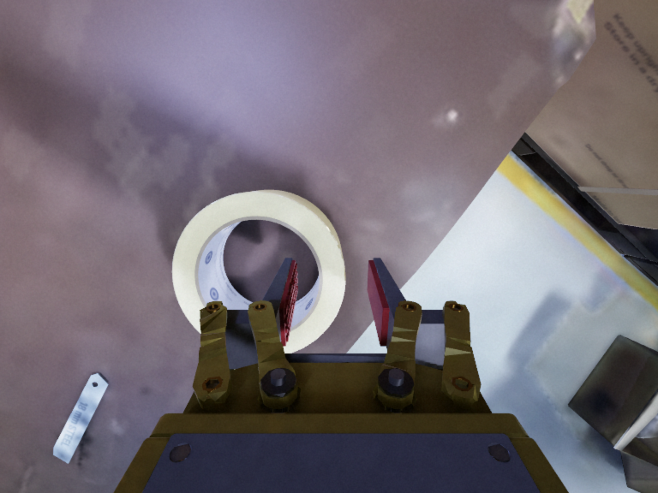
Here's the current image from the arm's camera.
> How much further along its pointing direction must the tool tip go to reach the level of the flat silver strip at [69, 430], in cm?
2
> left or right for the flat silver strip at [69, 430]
left
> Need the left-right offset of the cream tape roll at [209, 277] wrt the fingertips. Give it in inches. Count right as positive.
-3
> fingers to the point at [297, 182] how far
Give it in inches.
3
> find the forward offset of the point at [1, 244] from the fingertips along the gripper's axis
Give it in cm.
5
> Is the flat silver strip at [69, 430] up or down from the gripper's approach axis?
down
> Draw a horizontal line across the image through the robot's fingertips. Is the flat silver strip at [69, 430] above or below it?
below
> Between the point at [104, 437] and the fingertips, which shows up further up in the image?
the fingertips
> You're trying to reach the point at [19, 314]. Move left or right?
left
